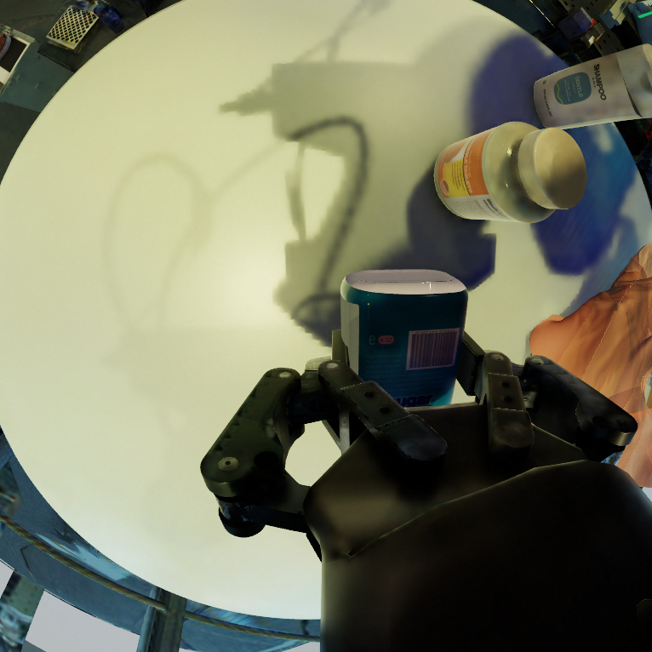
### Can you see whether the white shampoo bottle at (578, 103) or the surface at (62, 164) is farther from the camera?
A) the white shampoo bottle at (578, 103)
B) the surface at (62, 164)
B

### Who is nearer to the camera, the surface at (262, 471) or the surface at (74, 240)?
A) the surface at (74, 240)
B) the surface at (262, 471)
B

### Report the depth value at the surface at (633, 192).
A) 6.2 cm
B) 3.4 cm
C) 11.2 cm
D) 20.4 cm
D

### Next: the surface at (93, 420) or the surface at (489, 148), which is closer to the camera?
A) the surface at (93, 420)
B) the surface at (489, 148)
B

